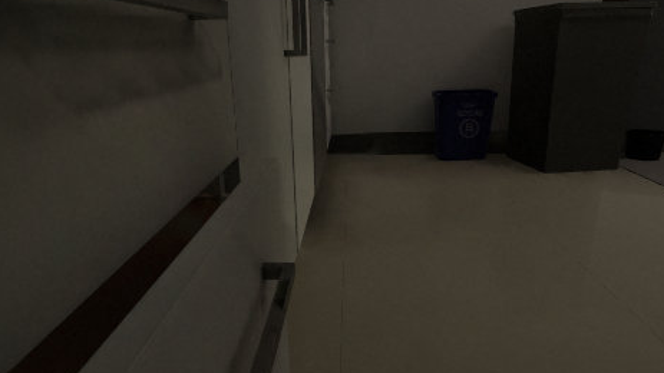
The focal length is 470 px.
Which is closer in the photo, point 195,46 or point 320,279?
point 195,46

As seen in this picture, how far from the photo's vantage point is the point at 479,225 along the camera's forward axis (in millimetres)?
1498

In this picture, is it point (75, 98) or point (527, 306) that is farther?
point (527, 306)

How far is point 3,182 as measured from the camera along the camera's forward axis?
165mm

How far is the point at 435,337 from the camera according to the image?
0.921 metres

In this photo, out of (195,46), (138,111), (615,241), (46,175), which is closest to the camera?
(46,175)

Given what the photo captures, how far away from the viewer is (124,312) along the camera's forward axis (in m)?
0.518

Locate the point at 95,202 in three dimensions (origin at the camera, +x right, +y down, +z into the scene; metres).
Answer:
(-0.116, 0.008, 0.225)

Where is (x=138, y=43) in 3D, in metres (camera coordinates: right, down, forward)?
(-0.114, -0.084, 0.274)

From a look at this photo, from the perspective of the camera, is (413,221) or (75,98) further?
(413,221)

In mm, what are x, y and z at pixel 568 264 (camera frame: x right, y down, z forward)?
(611, 204, 1226)

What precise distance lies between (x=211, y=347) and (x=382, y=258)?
1033mm

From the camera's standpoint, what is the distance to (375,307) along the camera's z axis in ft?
3.381

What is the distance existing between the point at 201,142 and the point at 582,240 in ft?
4.302

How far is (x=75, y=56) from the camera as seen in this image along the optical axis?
8.30 inches

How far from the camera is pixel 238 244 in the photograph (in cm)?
33.1

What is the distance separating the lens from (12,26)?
0.172m

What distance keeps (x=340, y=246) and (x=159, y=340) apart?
117.4 centimetres

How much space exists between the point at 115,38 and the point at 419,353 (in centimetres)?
78.9

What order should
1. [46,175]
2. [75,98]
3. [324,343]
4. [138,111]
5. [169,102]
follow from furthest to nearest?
[324,343] → [169,102] → [138,111] → [75,98] → [46,175]

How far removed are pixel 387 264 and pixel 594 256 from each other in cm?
55.8

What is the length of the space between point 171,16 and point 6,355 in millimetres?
240

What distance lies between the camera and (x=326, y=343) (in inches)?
35.61
